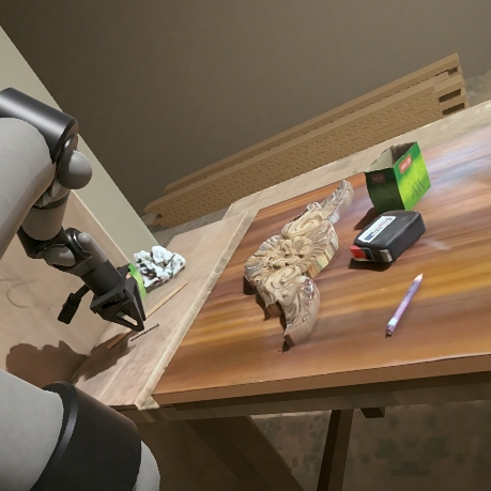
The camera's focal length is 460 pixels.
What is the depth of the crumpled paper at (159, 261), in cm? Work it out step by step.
Physical size ≈ 7.8 cm
Opposite edges: (154, 246), (166, 278)
Size in pixels = √((166 - 154)² + (278 - 246)²) = 34 px
Depth = focal length · physical size / size in pixels = 460 · 7.8 / 34 = 105.5 cm
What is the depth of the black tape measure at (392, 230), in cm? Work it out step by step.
Physical size ≈ 9.3 cm
Opposite edges: (362, 260), (414, 210)
Size in pixels = √((414 - 362)² + (260 - 210)²) = 72 px
Depth = focal length · physical size / size in pixels = 460 · 9.3 / 72 = 59.4 cm
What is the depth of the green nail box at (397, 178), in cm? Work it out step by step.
Physical size ≈ 9.6 cm
Opposite edges: (367, 187), (426, 170)
Size in pixels = √((426 - 367)² + (187 - 170)²) = 61 px
Depth = focal length · physical size / size in pixels = 460 · 9.6 / 61 = 72.4 cm
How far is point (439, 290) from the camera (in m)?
0.499
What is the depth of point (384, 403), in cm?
51.2
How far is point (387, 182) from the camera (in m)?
0.654
